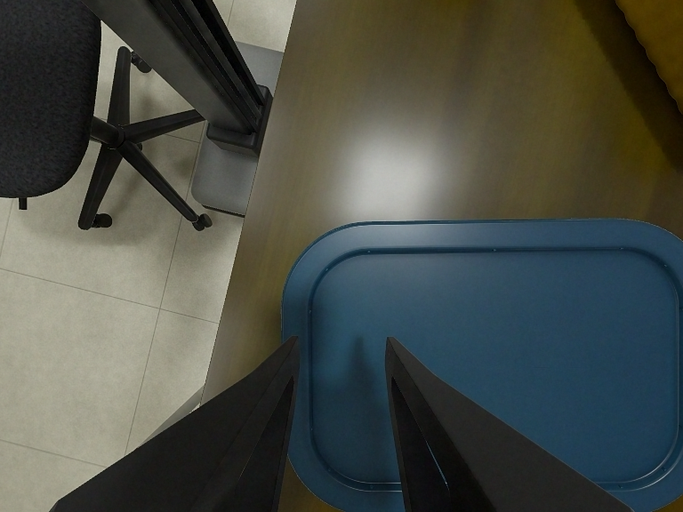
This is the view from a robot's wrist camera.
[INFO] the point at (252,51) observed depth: 30 in
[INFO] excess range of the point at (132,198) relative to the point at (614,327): 32 in
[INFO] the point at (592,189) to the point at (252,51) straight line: 34 in
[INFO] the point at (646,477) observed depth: 6 in
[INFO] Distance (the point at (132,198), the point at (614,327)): 48 in
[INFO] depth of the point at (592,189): 9 in
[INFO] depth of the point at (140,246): 38 in
